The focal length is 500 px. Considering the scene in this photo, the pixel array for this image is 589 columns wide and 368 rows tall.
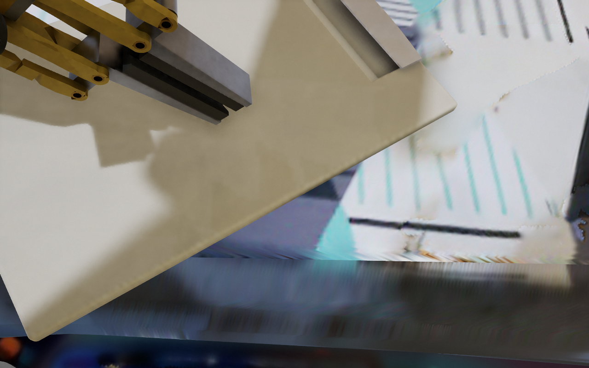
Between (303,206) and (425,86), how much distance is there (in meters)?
0.132

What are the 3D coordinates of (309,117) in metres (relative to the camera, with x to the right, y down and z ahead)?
(0.010, -0.046, 0.339)

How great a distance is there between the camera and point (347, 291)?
1.149 ft

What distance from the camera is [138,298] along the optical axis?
1.117ft

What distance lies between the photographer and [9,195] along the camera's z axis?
11.36 inches

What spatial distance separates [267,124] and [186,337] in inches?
6.41

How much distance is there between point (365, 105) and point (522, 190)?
123mm

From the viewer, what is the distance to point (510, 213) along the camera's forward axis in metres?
0.335

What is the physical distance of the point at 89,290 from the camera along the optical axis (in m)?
0.270

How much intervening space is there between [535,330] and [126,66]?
0.333m

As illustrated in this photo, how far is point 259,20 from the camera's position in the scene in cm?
37.2

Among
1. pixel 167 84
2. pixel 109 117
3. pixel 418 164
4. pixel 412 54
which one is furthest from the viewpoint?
pixel 412 54

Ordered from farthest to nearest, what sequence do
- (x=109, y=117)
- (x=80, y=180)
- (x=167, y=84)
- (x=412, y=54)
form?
(x=412, y=54) → (x=109, y=117) → (x=80, y=180) → (x=167, y=84)

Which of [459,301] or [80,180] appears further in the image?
[459,301]

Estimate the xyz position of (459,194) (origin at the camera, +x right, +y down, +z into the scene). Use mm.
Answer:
(111, 7, 336)

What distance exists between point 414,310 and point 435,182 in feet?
0.305

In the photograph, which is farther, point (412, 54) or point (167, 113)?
point (412, 54)

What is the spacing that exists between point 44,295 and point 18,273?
0.063 feet

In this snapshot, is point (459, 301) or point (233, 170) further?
point (459, 301)

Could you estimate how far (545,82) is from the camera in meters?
0.392

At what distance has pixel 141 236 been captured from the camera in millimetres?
287

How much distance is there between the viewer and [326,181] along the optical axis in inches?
12.86

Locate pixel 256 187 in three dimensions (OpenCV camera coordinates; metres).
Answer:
(-0.024, 0.002, 0.310)
